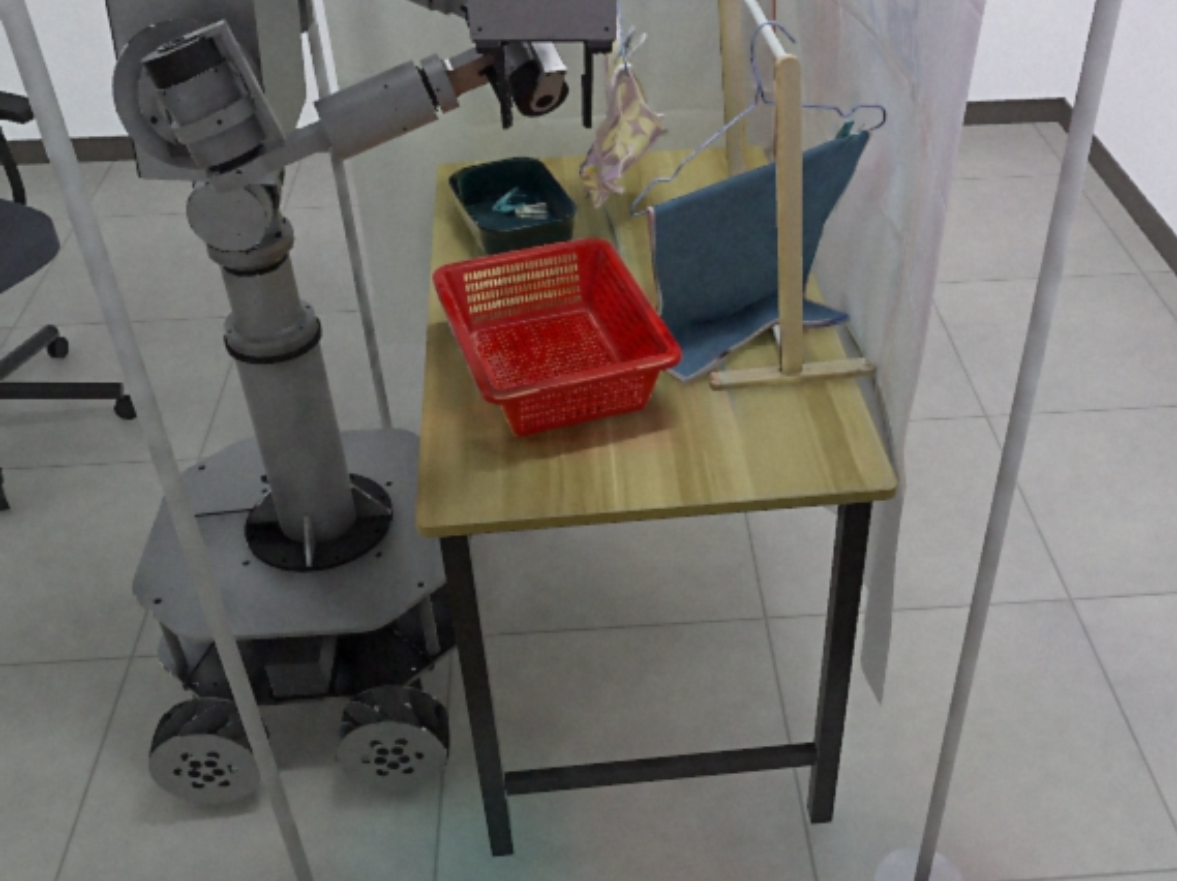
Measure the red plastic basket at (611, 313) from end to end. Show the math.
Physical size: about 26.7 cm
Edge pixels: (463, 355), (655, 312)
Size in the image = sqrt((655 - 463)^2 + (355 - 312)^2) = 197 px
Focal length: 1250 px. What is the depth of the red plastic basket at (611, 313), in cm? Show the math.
Depth = focal length * physical size / size in the image = 1250 * 26.7 / 197 = 169.4 cm
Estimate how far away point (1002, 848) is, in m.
2.008
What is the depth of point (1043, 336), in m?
1.289
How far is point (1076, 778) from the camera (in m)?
2.112
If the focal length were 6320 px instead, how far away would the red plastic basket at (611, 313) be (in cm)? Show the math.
Depth = focal length * physical size / size in the image = 6320 * 26.7 / 197 = 856.6 cm
